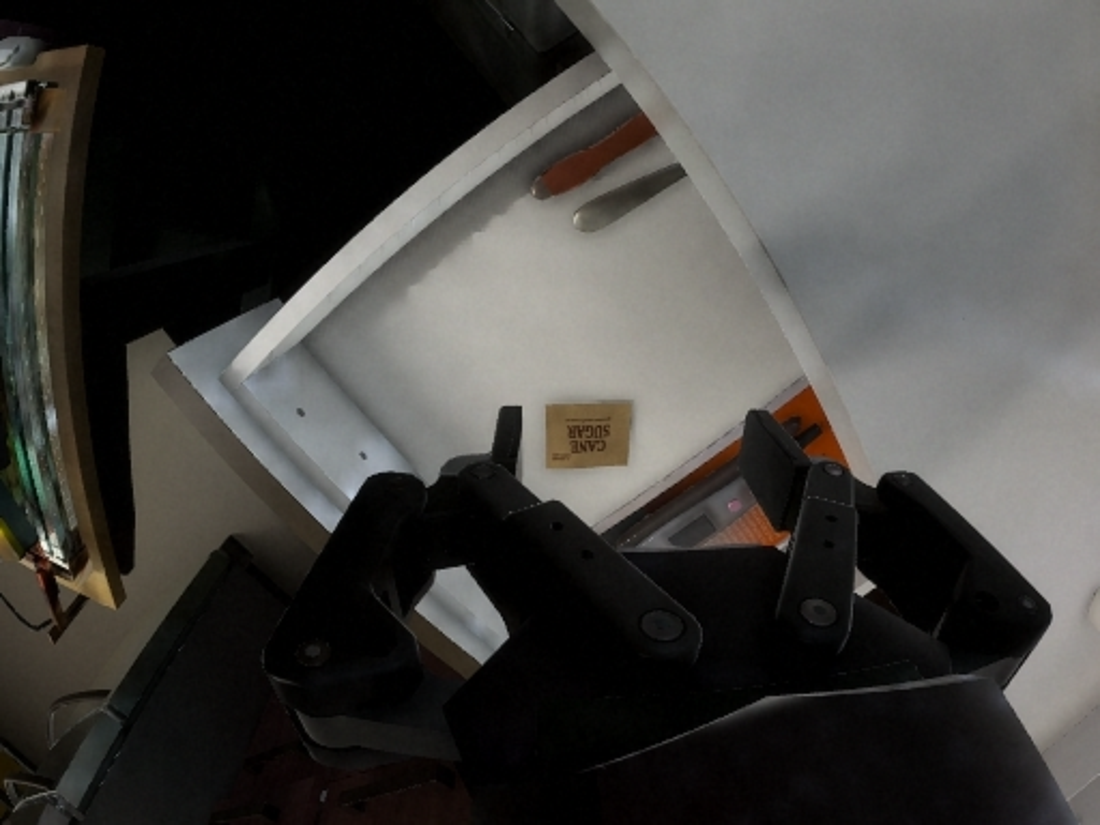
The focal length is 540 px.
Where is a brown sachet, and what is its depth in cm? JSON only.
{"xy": [585, 447], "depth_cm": 38.2}
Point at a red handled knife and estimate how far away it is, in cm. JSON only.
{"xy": [566, 172], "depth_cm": 30.4}
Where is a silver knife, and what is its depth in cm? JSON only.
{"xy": [583, 218], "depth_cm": 32.2}
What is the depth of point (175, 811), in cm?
65.4
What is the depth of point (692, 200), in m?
0.322
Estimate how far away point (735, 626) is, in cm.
7.7
